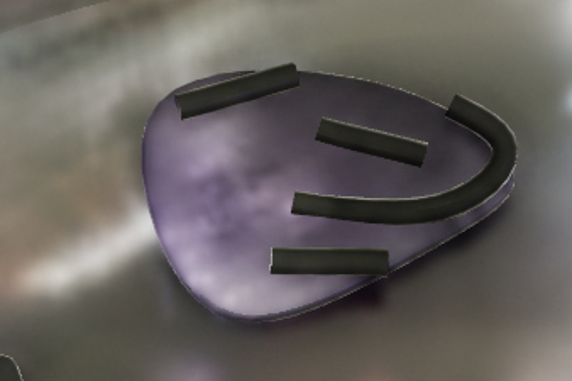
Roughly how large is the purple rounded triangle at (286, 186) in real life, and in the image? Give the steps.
Real size ~ 5.0 cm
Endpoints: (152, 220), (512, 130)
Size in the image = sqrt((512 - 152)**2 + (220 - 130)**2) = 371 px
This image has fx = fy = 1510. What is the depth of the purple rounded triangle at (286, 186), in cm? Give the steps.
Depth = focal length * real size / size in the image = 1510 * 5.0 / 371 = 20.4 cm
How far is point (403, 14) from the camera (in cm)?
22.0
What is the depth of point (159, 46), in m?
0.210
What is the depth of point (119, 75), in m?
0.207
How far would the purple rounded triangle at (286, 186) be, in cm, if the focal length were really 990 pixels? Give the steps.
Depth = focal length * real size / size in the image = 990 * 5.0 / 371 = 13.3 cm
